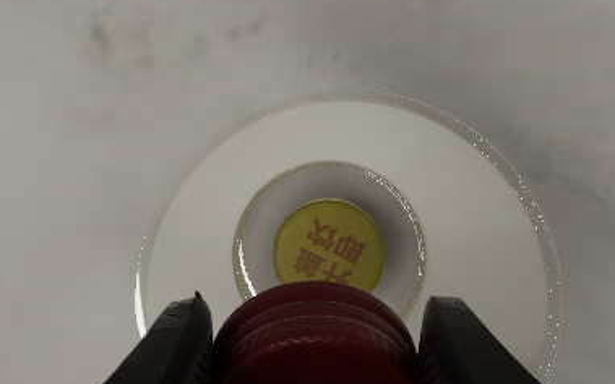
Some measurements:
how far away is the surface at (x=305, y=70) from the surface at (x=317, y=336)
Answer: 150mm.
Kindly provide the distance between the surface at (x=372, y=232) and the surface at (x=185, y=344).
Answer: 131mm.
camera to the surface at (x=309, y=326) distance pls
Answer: 113mm.
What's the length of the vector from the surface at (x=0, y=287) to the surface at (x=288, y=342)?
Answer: 165mm.
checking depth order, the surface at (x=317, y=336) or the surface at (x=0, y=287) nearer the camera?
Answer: The surface at (x=317, y=336).
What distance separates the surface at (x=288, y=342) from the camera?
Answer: 111mm.
